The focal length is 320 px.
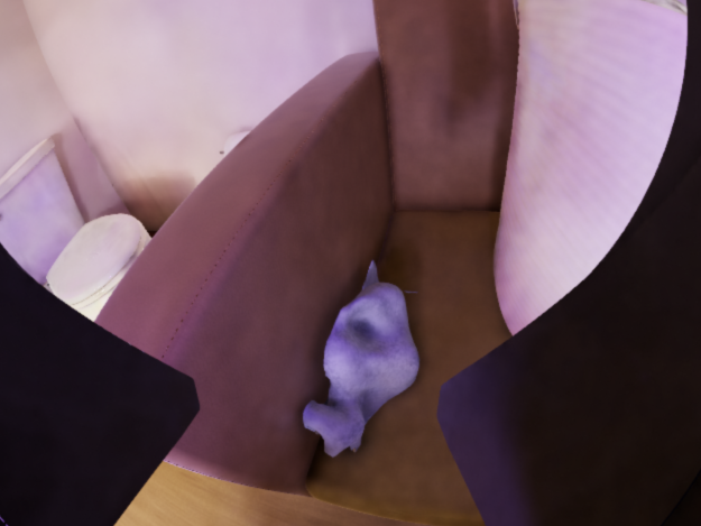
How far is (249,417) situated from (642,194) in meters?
0.280

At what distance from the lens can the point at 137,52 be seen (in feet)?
2.228

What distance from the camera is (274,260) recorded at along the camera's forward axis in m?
0.222

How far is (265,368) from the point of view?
0.218m

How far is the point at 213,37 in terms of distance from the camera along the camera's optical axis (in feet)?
2.071

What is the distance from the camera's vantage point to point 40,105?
75.9cm

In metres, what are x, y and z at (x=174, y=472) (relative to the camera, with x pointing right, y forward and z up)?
(-0.516, 0.699, -0.615)

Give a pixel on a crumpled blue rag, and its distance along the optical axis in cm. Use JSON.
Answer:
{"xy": [385, 367], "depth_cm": 31.7}

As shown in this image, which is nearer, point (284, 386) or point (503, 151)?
point (284, 386)

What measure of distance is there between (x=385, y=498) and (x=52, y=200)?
1.380 metres

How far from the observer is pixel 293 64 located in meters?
0.663

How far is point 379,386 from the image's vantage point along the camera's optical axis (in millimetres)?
328

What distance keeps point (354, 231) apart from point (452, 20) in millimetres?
367

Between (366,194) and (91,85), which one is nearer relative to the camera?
(366,194)

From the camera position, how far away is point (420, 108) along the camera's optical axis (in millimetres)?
472

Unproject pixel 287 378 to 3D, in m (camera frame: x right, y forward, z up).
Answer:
(-0.052, 0.252, -0.096)

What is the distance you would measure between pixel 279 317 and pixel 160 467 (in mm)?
912

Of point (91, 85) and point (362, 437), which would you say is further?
point (91, 85)
